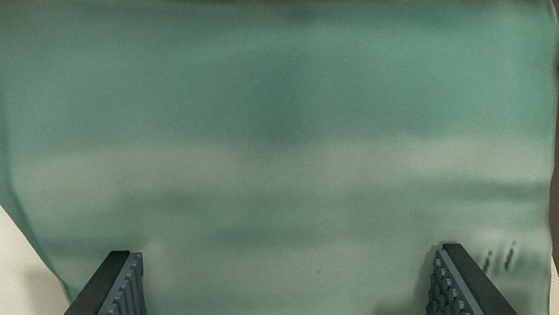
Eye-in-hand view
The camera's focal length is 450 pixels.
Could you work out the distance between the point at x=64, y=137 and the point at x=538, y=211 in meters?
approx 0.127m
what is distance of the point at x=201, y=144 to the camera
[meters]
Depth: 0.110m.
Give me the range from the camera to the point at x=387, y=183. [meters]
I'd say 0.114m.
